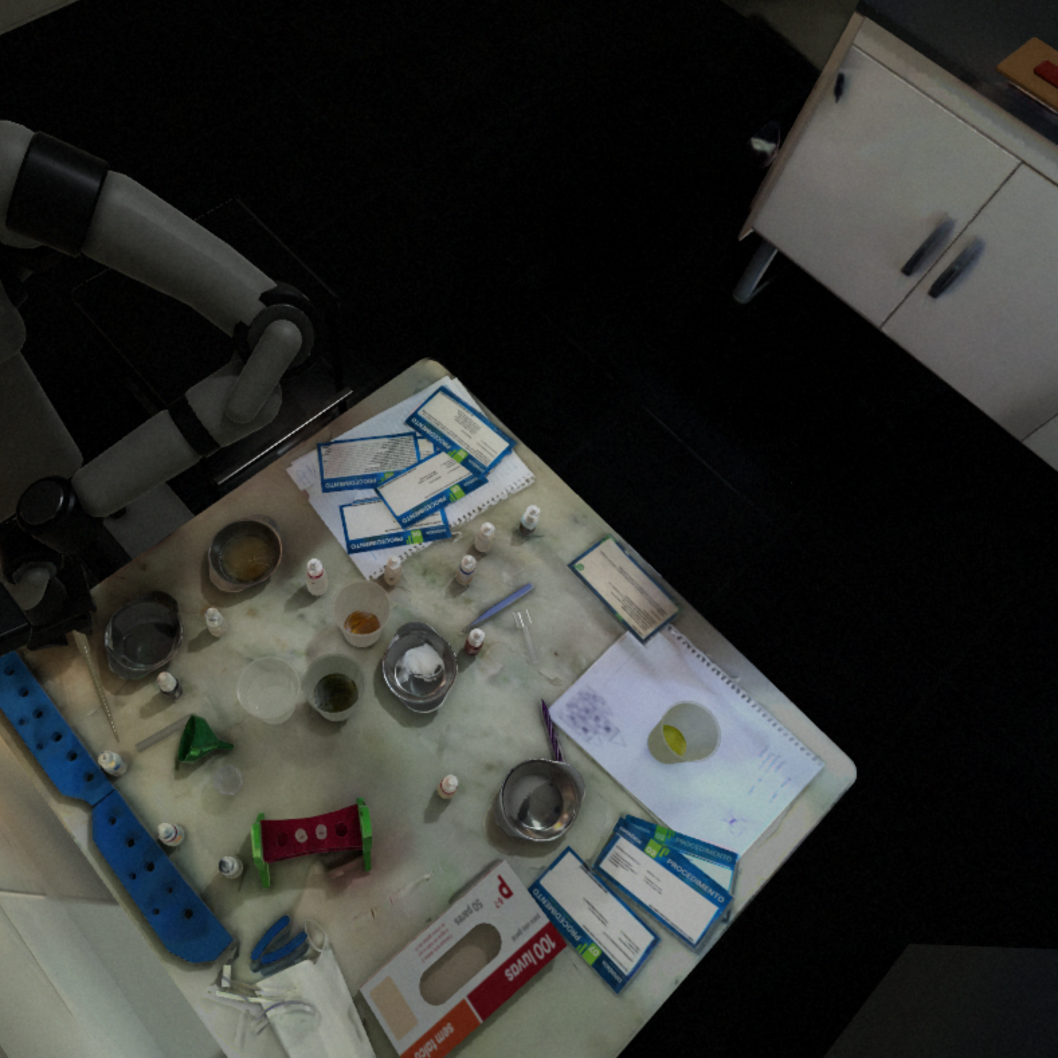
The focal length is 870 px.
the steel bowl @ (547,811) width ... 3.7 inches
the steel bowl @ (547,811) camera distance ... 40.3 inches
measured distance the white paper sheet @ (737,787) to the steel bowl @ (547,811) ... 9.3 inches
